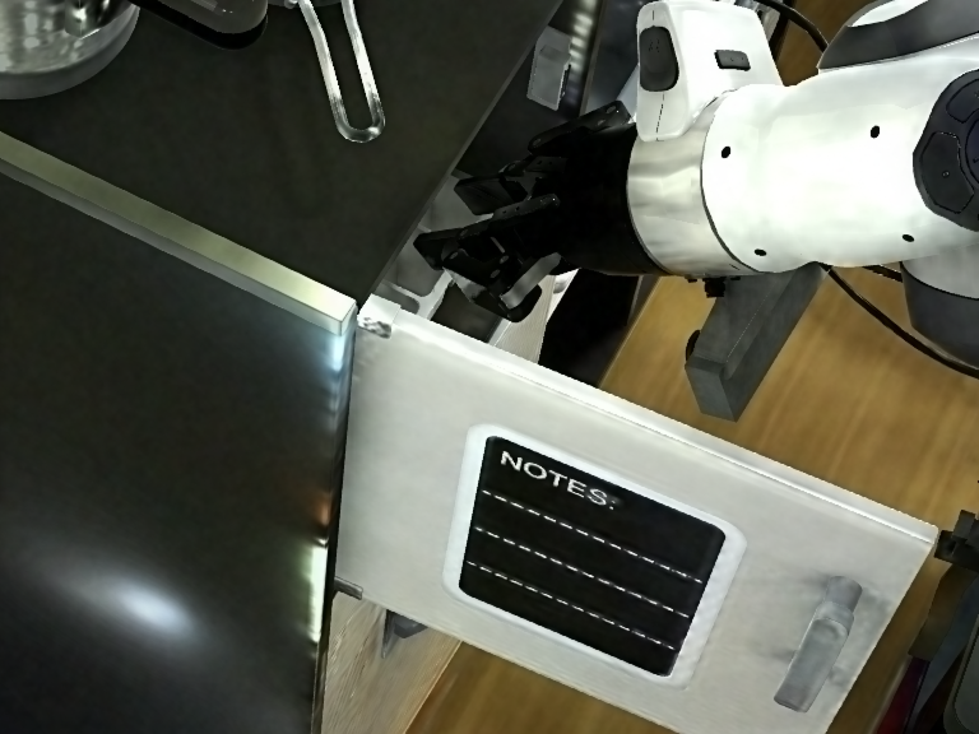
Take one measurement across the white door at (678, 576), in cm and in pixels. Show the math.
True size: about 26.5 cm
Opposite edges: (346, 439), (870, 655)
Size in the image = sqrt((870 - 346)^2 + (655 - 439)^2) = 567 px
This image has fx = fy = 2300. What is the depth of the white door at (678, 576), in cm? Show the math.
Depth = focal length * true size / size in the image = 2300 * 26.5 / 567 = 107.5 cm
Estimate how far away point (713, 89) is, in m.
1.054
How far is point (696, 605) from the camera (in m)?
1.089
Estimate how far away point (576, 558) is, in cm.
109.9
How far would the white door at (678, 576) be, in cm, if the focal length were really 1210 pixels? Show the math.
Depth = focal length * true size / size in the image = 1210 * 26.5 / 567 = 56.6 cm
